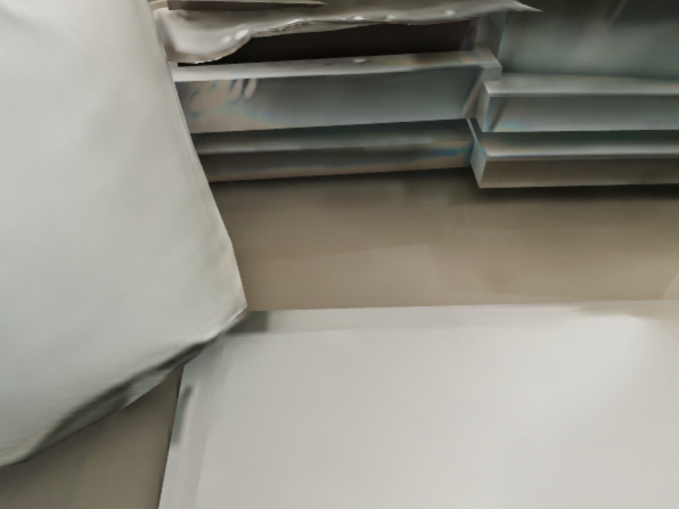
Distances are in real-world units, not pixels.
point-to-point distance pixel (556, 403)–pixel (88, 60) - 13.9 centimeters.
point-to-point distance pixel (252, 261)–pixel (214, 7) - 8.8 centimeters.
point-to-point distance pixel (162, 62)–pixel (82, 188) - 6.3 centimeters.
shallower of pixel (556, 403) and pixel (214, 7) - Pixel (556, 403).
